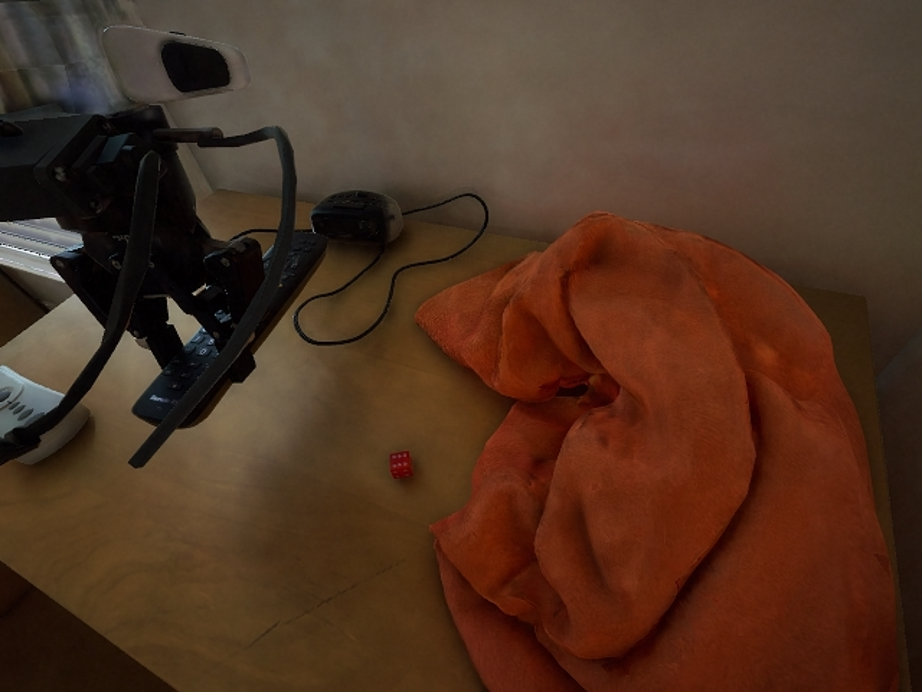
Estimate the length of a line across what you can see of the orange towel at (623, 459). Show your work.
True size ~ 25.2 cm
Edge pixels: (472, 471), (865, 442)
Size in pixels = sqrt((865 - 472)**2 + (471 - 442)**2) = 394 px
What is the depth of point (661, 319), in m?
0.245
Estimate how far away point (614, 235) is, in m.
0.296
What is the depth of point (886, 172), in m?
0.373
